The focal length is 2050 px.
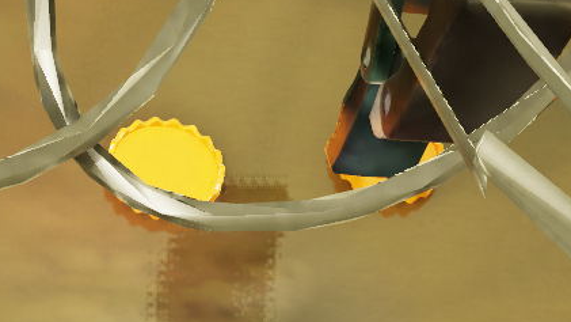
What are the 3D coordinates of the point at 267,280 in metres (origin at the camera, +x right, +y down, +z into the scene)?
(-0.005, 0.032, 0.540)

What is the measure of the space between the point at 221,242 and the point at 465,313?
6.8 cm

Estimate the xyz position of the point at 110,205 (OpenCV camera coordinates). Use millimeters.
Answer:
(-47, 12, 544)

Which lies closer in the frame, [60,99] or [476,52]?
[60,99]

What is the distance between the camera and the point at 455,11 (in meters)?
0.417

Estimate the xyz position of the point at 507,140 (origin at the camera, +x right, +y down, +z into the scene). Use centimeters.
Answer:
(3.6, -0.3, 32.9)

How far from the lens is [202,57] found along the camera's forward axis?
0.587 meters

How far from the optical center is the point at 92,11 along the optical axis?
0.589 meters

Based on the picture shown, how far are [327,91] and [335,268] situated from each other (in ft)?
0.210

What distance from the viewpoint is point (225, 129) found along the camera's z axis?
0.571m

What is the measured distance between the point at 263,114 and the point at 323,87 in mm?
23

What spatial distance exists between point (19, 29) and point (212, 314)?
0.351ft

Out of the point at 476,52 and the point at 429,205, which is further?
the point at 429,205

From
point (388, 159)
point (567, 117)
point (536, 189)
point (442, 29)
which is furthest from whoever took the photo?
point (567, 117)

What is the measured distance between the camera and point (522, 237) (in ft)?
1.874

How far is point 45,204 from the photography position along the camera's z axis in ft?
1.770

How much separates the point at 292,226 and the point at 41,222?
223 millimetres

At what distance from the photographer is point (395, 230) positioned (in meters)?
0.562

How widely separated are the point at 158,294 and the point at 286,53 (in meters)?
0.099

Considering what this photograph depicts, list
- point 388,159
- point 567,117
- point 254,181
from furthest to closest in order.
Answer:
point 567,117 > point 254,181 > point 388,159

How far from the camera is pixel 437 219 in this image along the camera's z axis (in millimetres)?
568

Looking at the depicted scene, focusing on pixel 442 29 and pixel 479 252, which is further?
pixel 479 252

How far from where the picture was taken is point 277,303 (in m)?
0.536
